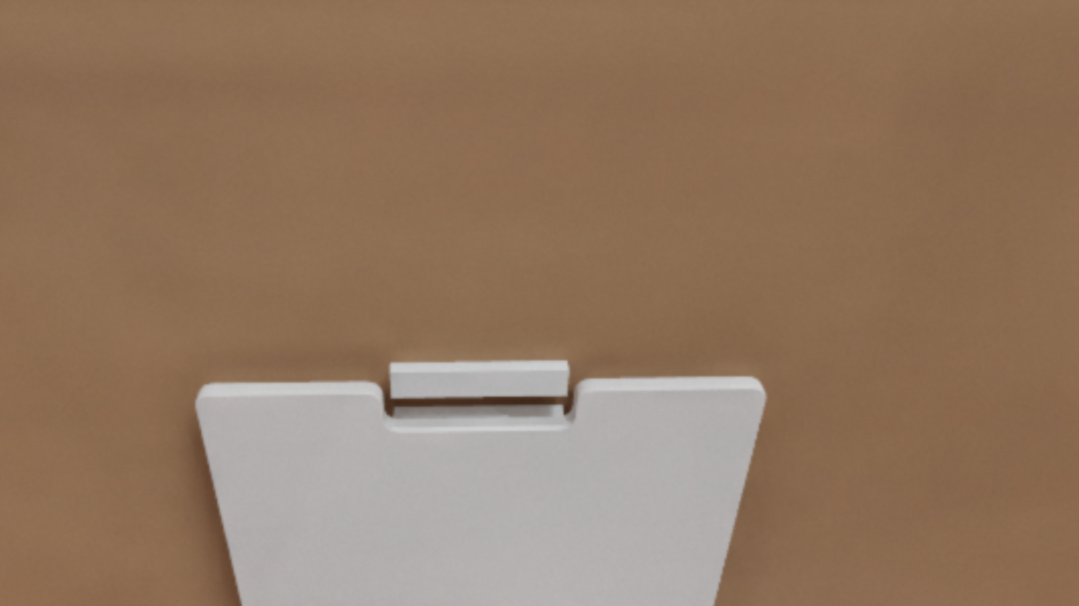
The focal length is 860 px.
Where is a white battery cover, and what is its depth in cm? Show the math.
Position in the image: (470, 592)
Opposite edges: (229, 551), (728, 545)
Size in the image = sqrt((728 - 229)**2 + (551 - 545)**2) = 499 px
Real size ~ 5.9 cm
Distance from the camera = focal length * real size / size in the image = 860 * 5.9 / 499 = 10.2 cm
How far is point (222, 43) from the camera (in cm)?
7.0
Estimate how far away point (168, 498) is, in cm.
10.0
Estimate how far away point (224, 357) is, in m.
0.09
